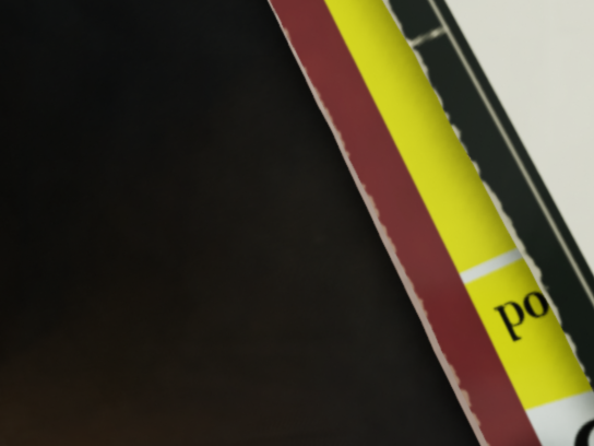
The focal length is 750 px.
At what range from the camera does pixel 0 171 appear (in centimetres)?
20.4

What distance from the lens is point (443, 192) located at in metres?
0.12

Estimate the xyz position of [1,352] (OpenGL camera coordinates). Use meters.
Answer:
(-0.088, -0.039, -0.221)

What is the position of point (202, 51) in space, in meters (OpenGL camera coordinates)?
(-0.019, 0.034, -0.158)

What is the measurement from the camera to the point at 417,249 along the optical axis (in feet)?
0.39

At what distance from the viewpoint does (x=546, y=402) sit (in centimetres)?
11.2

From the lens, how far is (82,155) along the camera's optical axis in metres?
0.18

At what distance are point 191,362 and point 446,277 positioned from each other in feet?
0.26

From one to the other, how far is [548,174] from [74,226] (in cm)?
13.2

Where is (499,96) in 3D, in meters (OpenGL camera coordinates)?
(0.024, 0.015, -0.092)

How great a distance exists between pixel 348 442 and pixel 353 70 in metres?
0.08

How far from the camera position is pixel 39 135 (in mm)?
192

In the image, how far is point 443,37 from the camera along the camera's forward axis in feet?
0.31

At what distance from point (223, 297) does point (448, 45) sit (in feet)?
0.29

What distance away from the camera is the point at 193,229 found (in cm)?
16.8

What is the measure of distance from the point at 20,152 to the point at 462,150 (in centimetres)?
12.8

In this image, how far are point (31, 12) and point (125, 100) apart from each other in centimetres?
3.5

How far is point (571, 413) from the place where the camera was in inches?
4.33
